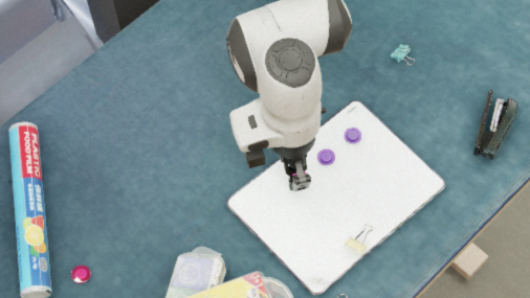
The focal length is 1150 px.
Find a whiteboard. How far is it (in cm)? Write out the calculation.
Position in the image: (331, 214)
Edge pixels: (269, 250), (399, 138)
Size in pixels = sqrt((399 - 269)^2 + (250 - 138)^2) = 172 px
Actual size: about 29.7 cm
Depth = focal length * actual size / size in pixels = 1150 * 29.7 / 172 = 198.6 cm
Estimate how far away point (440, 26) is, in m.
2.069
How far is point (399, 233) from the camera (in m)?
1.879
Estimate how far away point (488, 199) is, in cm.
191.8
